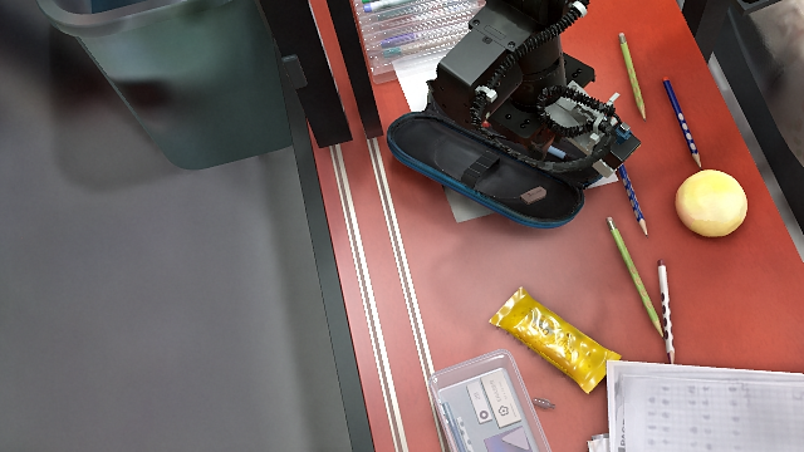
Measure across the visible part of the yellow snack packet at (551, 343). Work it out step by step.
True size: about 4.4 cm
Edge pixels: (542, 356), (567, 322)
Apparent size = sqrt((567 - 542)^2 + (356 - 322)^2) = 42 px
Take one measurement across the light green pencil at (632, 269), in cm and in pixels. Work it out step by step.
True size: about 14.4 cm
Edge pixels: (608, 217), (664, 339)
Apparent size = sqrt((664 - 608)^2 + (339 - 217)^2) = 134 px
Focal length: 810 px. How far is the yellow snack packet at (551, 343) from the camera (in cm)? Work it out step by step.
Distance = focal length * true size / apparent size = 810 * 4.4 / 42 = 84.9 cm
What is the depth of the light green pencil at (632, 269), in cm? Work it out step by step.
Distance = focal length * true size / apparent size = 810 * 14.4 / 134 = 87.0 cm
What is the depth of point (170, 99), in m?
1.64
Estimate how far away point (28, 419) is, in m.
1.68
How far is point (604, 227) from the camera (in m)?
0.89
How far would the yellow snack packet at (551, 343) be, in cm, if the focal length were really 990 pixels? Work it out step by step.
Distance = focal length * true size / apparent size = 990 * 4.4 / 42 = 103.7 cm
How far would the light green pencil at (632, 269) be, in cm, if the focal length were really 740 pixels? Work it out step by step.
Distance = focal length * true size / apparent size = 740 * 14.4 / 134 = 79.5 cm
